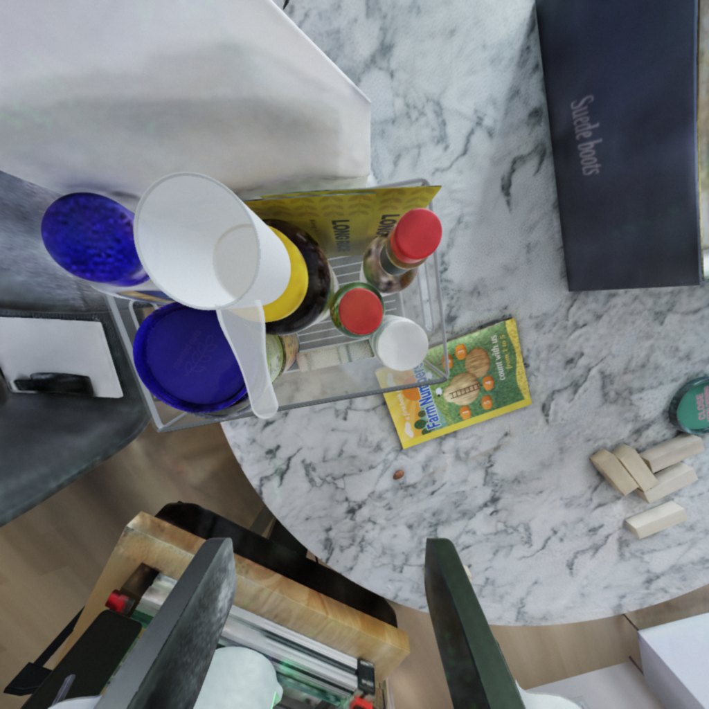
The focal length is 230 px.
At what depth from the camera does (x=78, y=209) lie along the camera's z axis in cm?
10.3

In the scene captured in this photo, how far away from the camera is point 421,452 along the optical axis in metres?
0.344

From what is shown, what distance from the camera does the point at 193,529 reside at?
456mm

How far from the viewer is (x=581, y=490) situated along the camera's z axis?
1.181ft

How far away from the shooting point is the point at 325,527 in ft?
1.220

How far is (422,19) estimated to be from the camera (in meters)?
0.239

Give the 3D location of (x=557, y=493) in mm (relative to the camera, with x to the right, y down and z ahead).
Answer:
(319, 218, 361)

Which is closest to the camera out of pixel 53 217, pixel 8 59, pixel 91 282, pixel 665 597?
pixel 8 59

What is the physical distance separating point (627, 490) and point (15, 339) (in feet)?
4.296

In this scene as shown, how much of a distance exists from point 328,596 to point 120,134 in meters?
0.716

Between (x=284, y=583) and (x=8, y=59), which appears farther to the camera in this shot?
(x=284, y=583)

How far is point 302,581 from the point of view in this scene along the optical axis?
482 millimetres

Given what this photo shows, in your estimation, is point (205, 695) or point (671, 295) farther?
point (205, 695)

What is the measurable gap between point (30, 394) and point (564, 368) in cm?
121.7

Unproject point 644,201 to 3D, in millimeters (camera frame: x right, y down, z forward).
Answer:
(250, -131, 197)

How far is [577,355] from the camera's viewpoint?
315mm

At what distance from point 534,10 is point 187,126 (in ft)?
1.311

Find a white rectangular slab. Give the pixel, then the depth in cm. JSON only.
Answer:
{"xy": [75, 338], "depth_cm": 57.9}
